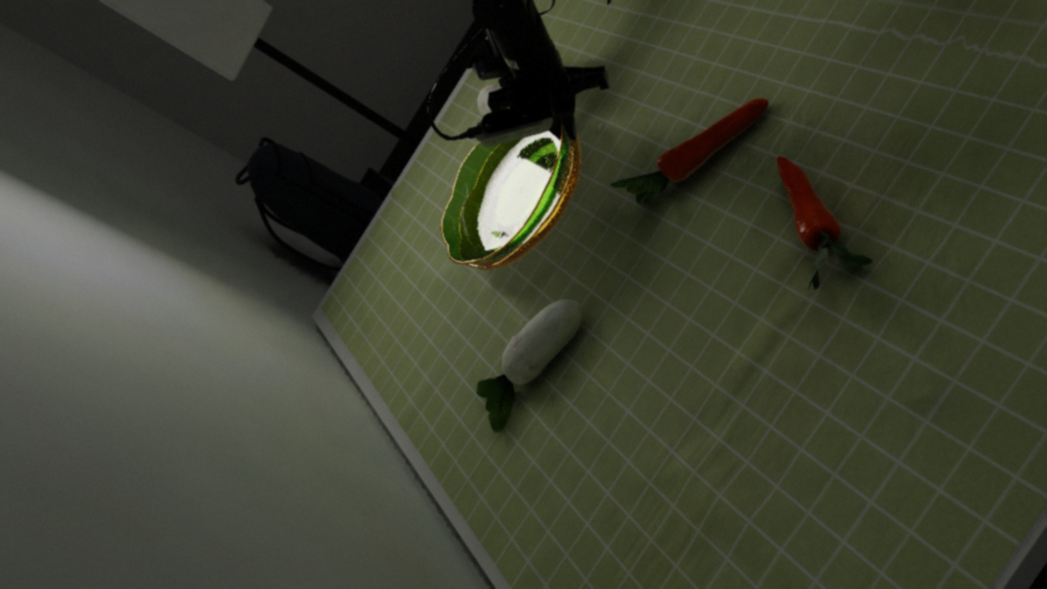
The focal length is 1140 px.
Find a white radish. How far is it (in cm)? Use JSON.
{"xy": [552, 334], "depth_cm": 132.7}
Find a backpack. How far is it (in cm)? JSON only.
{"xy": [305, 207], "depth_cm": 238.6}
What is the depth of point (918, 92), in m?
1.094
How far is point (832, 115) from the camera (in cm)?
117.6
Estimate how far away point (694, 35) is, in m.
1.453
